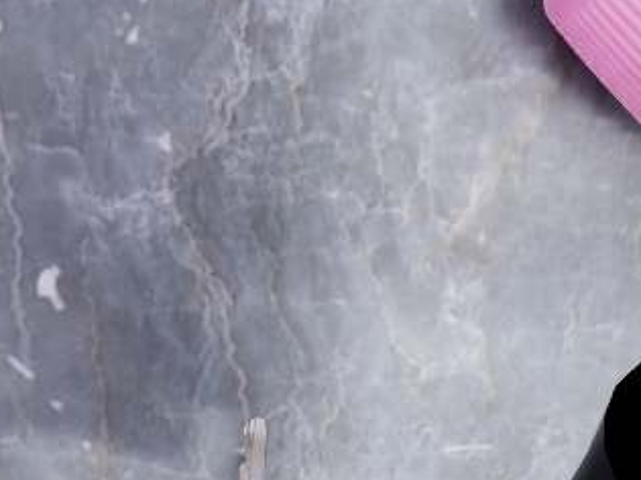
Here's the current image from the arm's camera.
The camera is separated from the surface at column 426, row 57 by 109 millimeters.
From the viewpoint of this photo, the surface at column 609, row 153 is 115 millimeters away.
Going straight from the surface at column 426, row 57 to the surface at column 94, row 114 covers 83 millimeters.
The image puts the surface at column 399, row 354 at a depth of 120 millimeters.
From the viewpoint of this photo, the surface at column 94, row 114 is 106 millimeters away.
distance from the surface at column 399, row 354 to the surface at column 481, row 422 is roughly 28 millimeters
